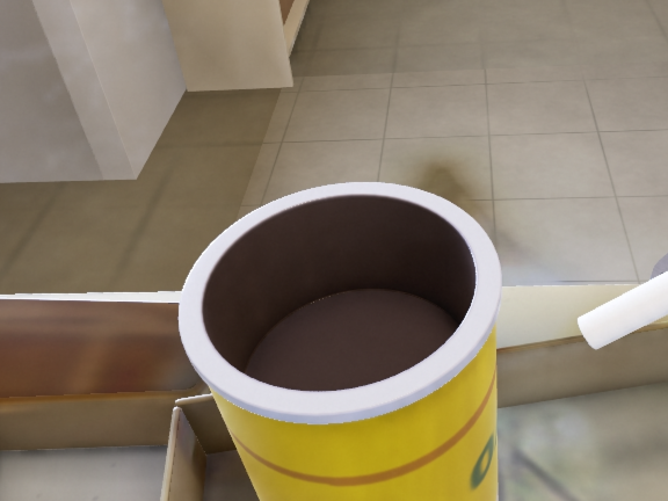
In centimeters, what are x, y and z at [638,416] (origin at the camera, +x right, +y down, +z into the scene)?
(19.6, 10.7, 45.0)

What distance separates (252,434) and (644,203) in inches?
68.73

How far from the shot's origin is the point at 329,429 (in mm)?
249

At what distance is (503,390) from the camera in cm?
46.1

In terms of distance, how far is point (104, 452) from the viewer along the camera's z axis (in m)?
0.509

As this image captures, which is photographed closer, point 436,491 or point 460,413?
point 460,413

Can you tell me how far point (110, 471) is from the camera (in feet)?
1.629

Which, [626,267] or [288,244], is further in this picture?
[626,267]

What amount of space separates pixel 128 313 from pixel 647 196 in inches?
63.95

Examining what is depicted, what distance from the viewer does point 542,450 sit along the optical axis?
44.6 centimetres

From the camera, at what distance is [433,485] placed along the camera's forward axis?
28.6 centimetres

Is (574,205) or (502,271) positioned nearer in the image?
(502,271)

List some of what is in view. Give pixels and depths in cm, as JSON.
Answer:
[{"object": "yellow can", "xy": [371, 407], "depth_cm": 23.8}]

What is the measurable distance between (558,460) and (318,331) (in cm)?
19.4

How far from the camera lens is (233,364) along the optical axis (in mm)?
325

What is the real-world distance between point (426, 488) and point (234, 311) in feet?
0.374

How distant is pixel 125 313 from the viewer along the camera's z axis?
52.1cm

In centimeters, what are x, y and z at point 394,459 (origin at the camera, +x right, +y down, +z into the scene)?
(2.3, 7.8, 26.5)
